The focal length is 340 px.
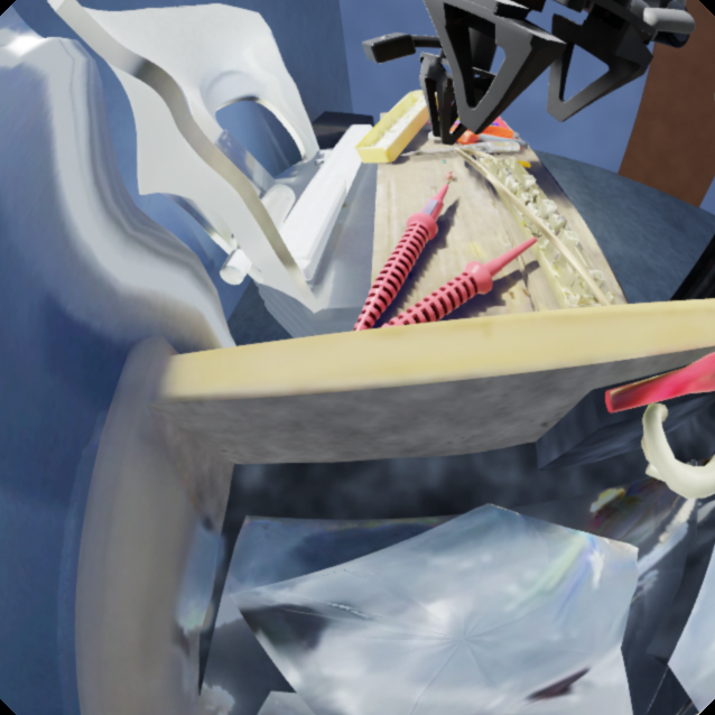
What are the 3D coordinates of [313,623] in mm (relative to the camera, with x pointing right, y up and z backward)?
(-13, -77, -77)

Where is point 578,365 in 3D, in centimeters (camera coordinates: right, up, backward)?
(6.9, -0.3, -9.0)

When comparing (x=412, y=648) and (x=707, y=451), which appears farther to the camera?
(x=707, y=451)

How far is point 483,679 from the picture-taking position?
60 mm

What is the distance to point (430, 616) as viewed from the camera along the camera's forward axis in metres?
0.075

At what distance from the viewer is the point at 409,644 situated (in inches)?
2.76

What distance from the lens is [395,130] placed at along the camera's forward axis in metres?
0.472

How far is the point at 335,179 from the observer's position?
455mm

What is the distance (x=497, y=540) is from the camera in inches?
3.41

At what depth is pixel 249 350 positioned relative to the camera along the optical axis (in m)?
0.112

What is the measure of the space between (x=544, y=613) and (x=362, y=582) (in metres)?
0.055

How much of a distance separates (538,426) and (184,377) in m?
0.147

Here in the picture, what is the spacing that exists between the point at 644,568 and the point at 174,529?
0.202 meters

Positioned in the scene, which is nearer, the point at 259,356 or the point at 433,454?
the point at 259,356

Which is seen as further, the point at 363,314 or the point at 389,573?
the point at 363,314

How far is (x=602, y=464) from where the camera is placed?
0.149 metres

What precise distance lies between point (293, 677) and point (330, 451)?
3.84 inches
